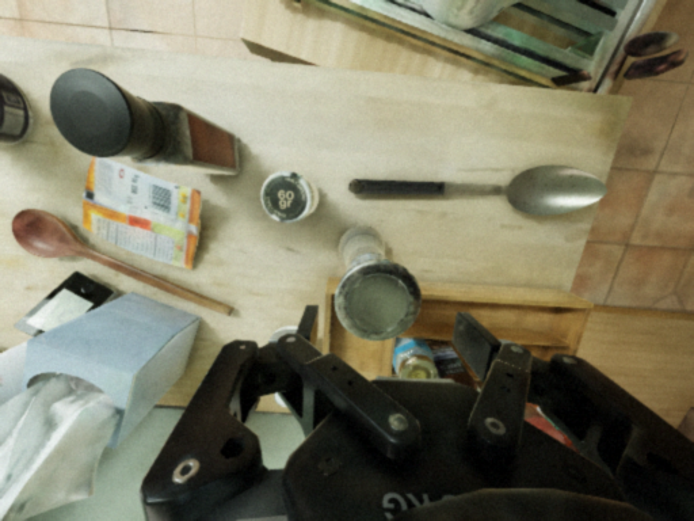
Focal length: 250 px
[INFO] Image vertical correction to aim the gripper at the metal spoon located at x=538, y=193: Up
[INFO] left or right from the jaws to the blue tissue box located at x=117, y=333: Left
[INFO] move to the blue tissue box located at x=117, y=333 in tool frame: 301 mm left / 86 mm down / 124 mm forward
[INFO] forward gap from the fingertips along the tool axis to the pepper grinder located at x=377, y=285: 17 mm
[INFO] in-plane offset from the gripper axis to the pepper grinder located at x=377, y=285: 1 mm left / 13 mm up
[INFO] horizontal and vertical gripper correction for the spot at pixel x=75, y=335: 326 mm left / 76 mm down
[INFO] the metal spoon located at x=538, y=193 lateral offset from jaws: 240 mm right
